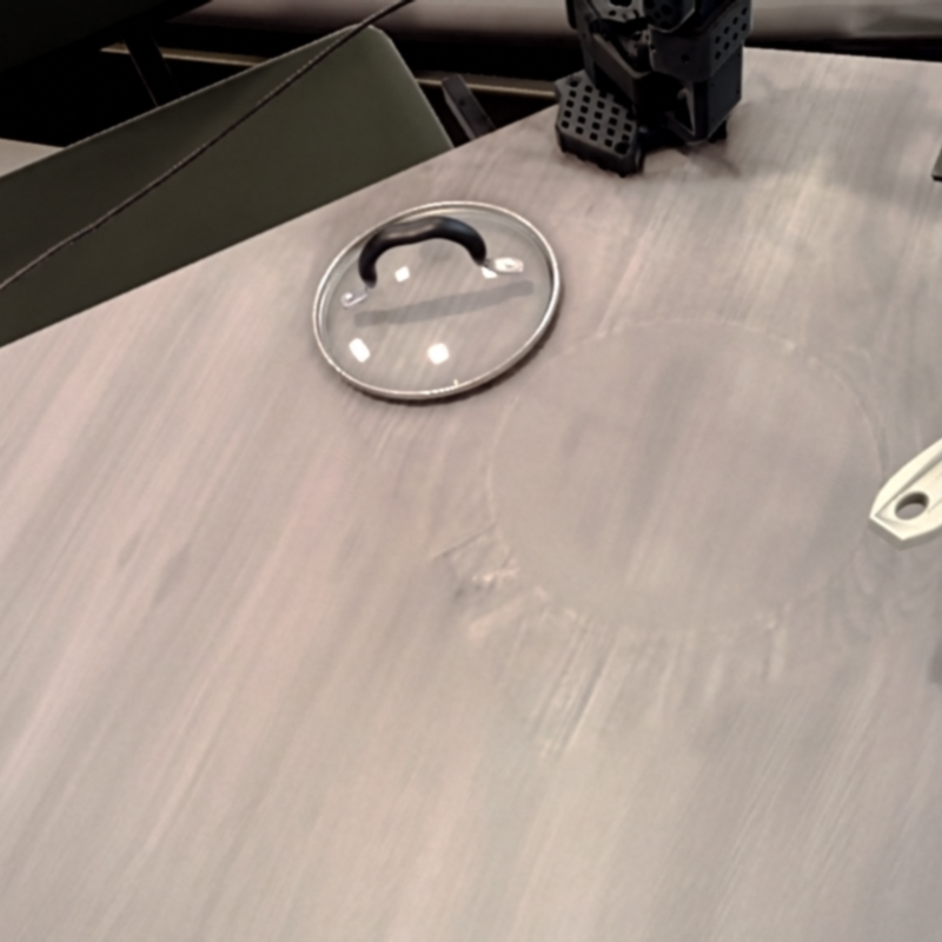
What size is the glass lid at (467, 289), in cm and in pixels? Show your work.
True size ≈ 14.5 cm
Edges: (315, 340), (555, 260)
Size in pixels = √((555 - 315)² + (340 - 260)²) = 253 px
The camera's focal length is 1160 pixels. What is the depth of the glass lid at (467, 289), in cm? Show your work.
Depth = focal length · true size / size in pixels = 1160 · 14.5 / 253 = 66.5 cm
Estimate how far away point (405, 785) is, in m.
0.529
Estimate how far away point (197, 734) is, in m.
0.571
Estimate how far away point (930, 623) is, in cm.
50.6
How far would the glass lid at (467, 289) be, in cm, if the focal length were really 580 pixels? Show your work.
Depth = focal length · true size / size in pixels = 580 · 14.5 / 253 = 33.2 cm
